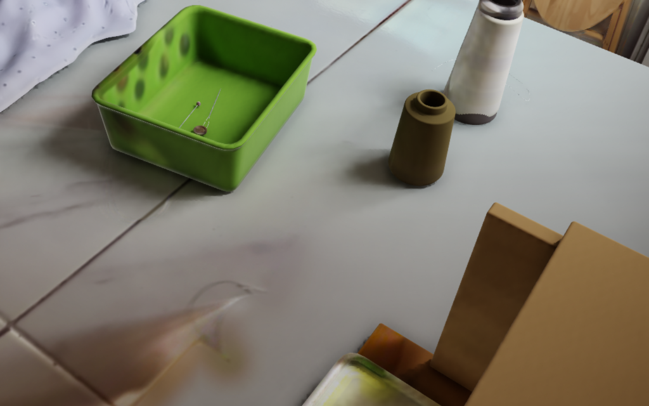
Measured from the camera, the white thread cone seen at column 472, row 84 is 58 centimeters away.
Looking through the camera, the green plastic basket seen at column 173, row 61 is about 60 centimeters away.
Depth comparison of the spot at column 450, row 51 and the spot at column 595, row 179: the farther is the spot at column 450, row 51.
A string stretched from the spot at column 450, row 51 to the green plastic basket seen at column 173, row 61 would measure 26 centimeters.
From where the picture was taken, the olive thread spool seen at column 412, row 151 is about 52 centimeters away.
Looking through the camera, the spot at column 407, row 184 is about 55 centimeters away.
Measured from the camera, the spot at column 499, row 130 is 60 centimeters away.
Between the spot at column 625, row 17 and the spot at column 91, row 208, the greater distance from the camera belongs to the spot at column 625, row 17.
